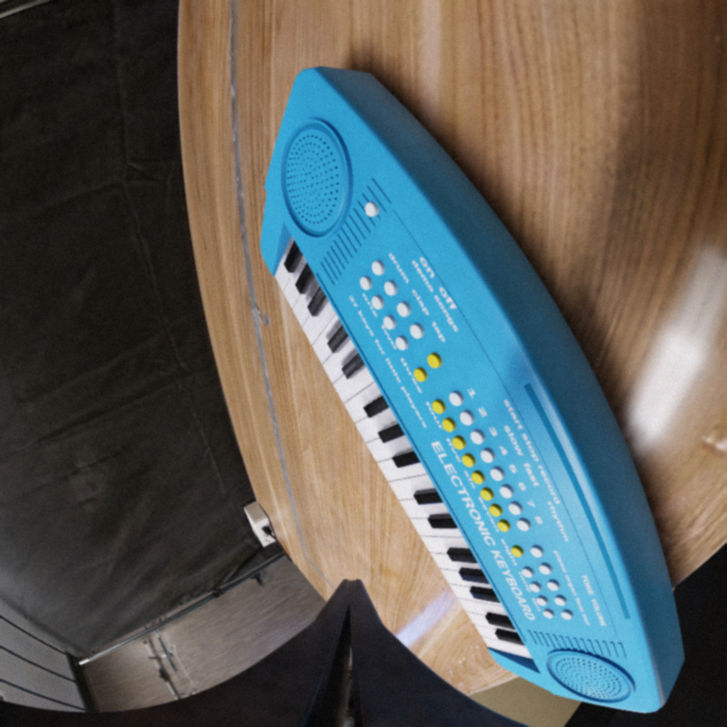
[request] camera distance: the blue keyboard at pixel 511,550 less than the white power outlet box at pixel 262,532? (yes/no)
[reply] yes
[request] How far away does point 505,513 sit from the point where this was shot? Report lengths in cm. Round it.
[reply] 15 centimeters
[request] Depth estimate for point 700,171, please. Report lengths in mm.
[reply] 76 millimeters
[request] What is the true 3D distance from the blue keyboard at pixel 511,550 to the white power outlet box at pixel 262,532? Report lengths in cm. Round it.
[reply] 94 centimeters
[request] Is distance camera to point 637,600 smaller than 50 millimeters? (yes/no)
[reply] no
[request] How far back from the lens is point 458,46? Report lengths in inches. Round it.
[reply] 5 inches
